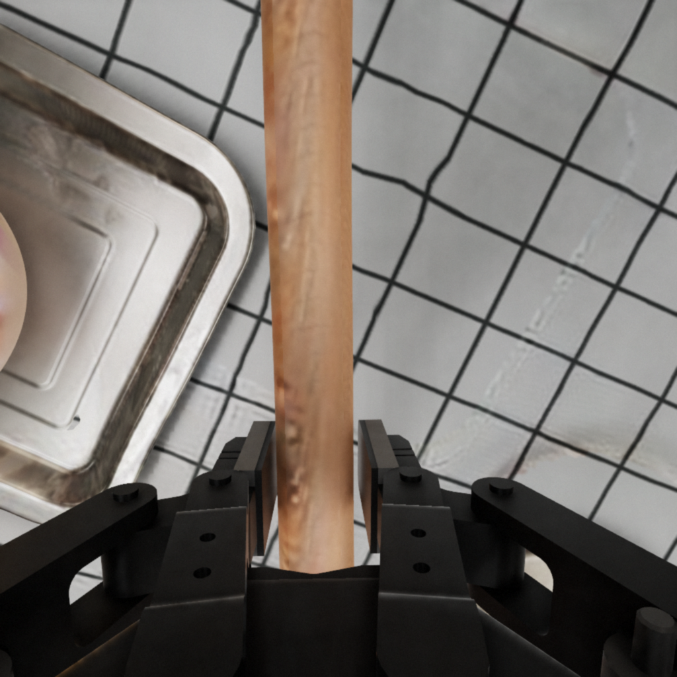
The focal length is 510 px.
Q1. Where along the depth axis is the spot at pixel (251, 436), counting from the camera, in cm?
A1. Around 14.0 centimetres

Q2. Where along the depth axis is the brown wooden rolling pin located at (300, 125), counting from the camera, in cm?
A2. Around 12.0 centimetres

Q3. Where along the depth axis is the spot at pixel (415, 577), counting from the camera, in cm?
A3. Around 7.2 centimetres

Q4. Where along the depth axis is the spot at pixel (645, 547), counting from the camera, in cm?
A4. Around 26.2 centimetres

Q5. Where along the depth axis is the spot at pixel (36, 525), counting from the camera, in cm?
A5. Around 24.9 centimetres

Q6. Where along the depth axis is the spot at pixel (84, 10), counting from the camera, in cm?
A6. Around 20.4 centimetres

